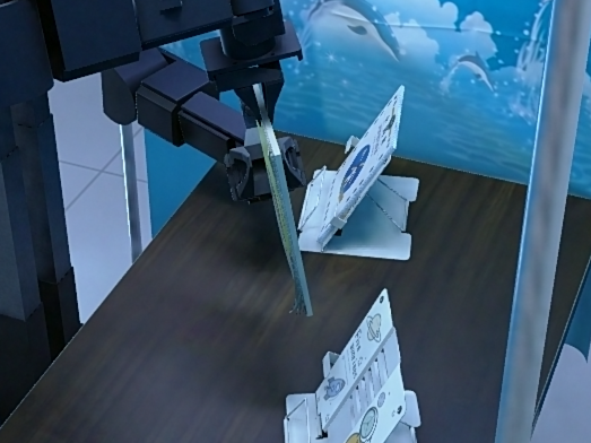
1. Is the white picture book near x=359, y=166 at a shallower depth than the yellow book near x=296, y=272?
No.
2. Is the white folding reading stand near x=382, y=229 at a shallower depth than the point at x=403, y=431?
No.
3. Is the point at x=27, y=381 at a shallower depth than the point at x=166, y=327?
No.
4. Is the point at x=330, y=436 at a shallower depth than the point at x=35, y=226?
Yes.
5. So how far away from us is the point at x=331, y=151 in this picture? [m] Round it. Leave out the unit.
2.1
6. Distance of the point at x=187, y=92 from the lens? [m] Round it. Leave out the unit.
1.9
